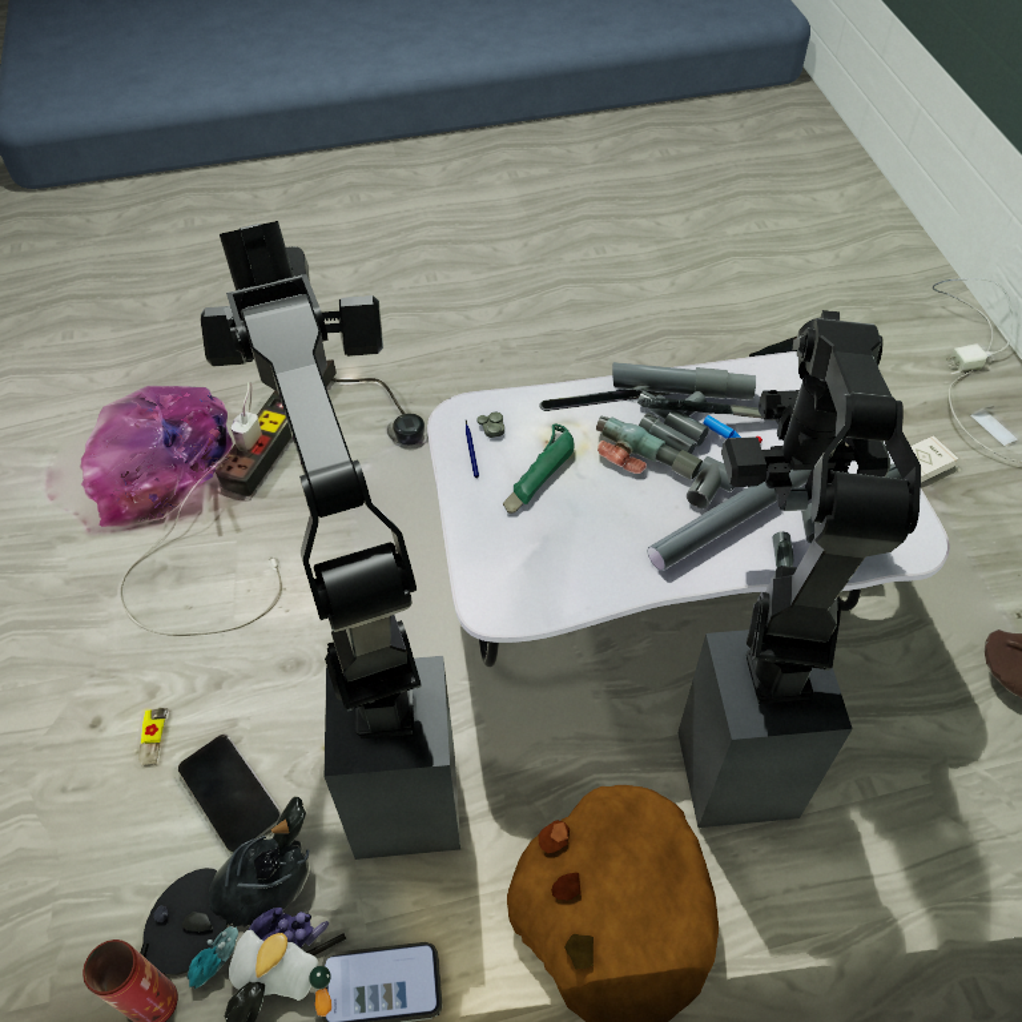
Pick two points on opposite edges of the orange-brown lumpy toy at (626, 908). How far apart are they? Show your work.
Physical size ≈ 23.3 cm
Edges: (544, 966), (702, 855)
Apparent size = sqrt((702 - 544)^2 + (966 - 855)^2) = 193 px
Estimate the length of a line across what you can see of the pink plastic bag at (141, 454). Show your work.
Physical size ≈ 24.1 cm
Edges: (80, 468), (230, 435)
Apparent size = sqrt((230 - 80)^2 + (468 - 435)^2) = 154 px
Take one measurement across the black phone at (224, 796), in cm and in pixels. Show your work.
Physical size ≈ 8.3 cm
Edges: (203, 811), (256, 775)
Apparent size = sqrt((256 - 203)^2 + (811 - 775)^2) = 64 px
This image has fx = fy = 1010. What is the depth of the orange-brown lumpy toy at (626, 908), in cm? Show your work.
Distance = focal length * physical size / apparent size = 1010 * 23.3 / 193 = 121.9 cm
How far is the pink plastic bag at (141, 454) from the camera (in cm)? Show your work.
Distance = focal length * physical size / apparent size = 1010 * 24.1 / 154 = 158.1 cm
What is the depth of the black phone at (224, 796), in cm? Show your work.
Distance = focal length * physical size / apparent size = 1010 * 8.3 / 64 = 131.0 cm
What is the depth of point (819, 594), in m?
1.013
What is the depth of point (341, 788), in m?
1.153
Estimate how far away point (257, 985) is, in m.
1.206
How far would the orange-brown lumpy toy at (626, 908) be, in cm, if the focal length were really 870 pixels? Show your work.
Distance = focal length * physical size / apparent size = 870 * 23.3 / 193 = 105.0 cm
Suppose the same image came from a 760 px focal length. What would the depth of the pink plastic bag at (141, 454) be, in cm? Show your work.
Distance = focal length * physical size / apparent size = 760 * 24.1 / 154 = 118.9 cm
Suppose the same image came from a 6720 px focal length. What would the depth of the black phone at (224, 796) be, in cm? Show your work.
Distance = focal length * physical size / apparent size = 6720 * 8.3 / 64 = 871.5 cm
